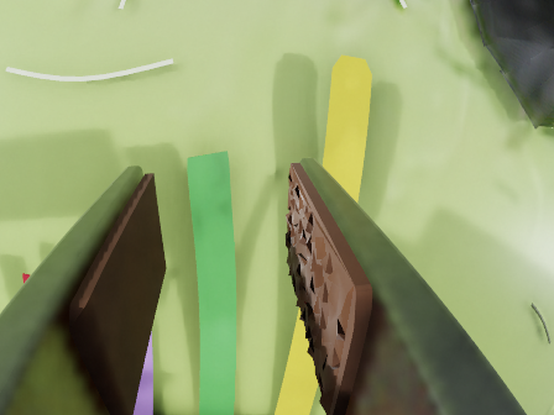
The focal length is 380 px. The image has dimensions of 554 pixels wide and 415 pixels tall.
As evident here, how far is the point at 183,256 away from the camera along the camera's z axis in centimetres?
12.5

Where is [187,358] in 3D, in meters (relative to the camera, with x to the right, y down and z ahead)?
(-0.032, 0.055, 0.128)

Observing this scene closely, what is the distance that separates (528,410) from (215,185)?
0.658 feet

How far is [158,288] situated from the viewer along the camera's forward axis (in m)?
0.078

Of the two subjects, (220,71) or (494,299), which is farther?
(494,299)

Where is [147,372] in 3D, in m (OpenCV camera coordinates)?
(-0.046, 0.060, 0.124)

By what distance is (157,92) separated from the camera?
0.390 ft

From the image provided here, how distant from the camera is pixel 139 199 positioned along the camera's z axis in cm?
6.5

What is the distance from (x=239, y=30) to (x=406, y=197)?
0.271ft

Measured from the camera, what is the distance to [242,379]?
13.2 cm

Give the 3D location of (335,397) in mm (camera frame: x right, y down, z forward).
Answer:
(8, 26, 47)

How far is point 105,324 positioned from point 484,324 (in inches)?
6.16

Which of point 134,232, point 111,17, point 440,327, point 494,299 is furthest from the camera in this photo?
point 494,299

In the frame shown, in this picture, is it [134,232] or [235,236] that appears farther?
[235,236]

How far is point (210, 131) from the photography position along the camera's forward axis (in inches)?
4.83

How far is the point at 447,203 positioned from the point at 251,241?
75mm

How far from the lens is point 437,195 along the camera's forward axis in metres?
0.137

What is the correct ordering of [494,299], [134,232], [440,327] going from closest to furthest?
1. [440,327]
2. [134,232]
3. [494,299]

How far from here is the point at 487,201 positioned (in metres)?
0.140

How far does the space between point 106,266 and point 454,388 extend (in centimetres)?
4.2

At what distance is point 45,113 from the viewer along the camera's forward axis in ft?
0.371

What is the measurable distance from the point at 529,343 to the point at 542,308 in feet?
0.060

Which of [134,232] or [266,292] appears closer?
[134,232]
